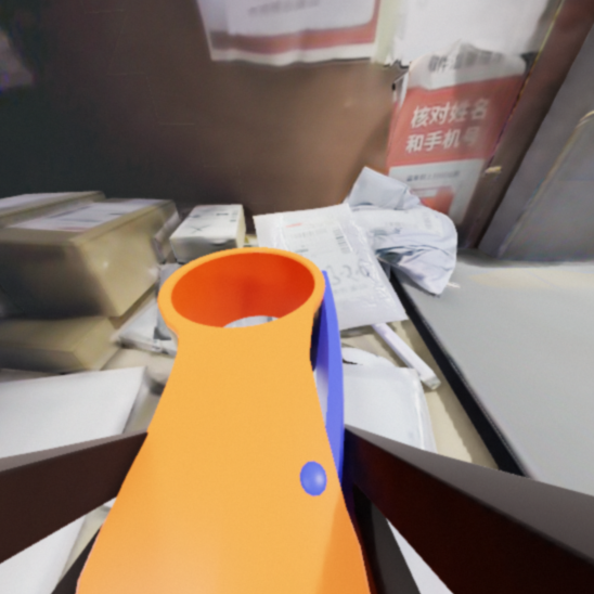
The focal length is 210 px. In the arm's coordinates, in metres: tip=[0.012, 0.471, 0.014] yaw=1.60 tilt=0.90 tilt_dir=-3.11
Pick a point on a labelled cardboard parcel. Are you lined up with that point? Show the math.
Labelled cardboard parcel: pixel (62, 262)
Spot straight below the gripper: (272, 517)
Error right in the picture ~ -0.175 m
Error up in the picture ~ 0.129 m
Picture right, in the arm's axes = (cos(yaw), sin(yaw)) = (cos(1.60), sin(1.60)) = (-0.029, 1.000)
Picture up, in the arm's axes = (-sin(yaw), cos(yaw)) = (-1.000, -0.029)
Move = error right * picture right + error up * picture up = -0.175 * (-0.029, 1.000) + 0.129 * (-1.000, -0.029) = (-0.124, -0.179) m
New position = tip + move = (0.012, 0.471) + (-0.124, -0.179) = (-0.112, 0.292) m
Length of the move = sqrt((-0.124)**2 + (-0.179)**2) = 0.218 m
Lined up (within 0.02 m)? 0.218 >= 0.02, so no
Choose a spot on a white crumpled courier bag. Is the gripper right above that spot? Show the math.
White crumpled courier bag: pixel (377, 203)
Spot straight below the gripper: (272, 517)
Error right in the picture ~ 0.154 m
Error up in the picture ~ 0.331 m
Picture right, in the arm's axes = (cos(yaw), sin(yaw)) = (cos(1.60), sin(1.60)) = (-0.029, 1.000)
Picture up, in the arm's axes = (-sin(yaw), cos(yaw)) = (-1.000, -0.029)
Move = error right * picture right + error up * picture up = 0.154 * (-0.029, 1.000) + 0.331 * (-1.000, -0.029) = (-0.335, 0.144) m
New position = tip + move = (0.012, 0.471) + (-0.335, 0.144) = (-0.323, 0.615) m
Length of the move = sqrt((-0.335)**2 + 0.144**2) = 0.365 m
Lined up (within 0.02 m)? 0.365 >= 0.02, so no
